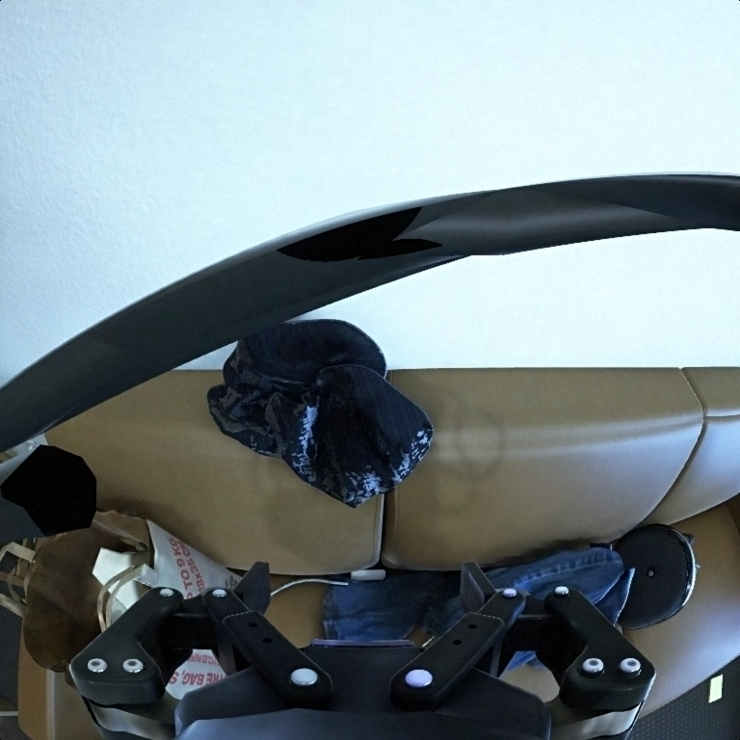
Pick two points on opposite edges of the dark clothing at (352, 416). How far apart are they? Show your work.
Physical size: about 24.7 cm
Edges: (235, 347), (422, 457)
Apparent size = sqrt((422 - 235)^2 + (457 - 347)^2) = 217 px
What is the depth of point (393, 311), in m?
0.428
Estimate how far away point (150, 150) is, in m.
0.252
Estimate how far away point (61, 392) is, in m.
0.017
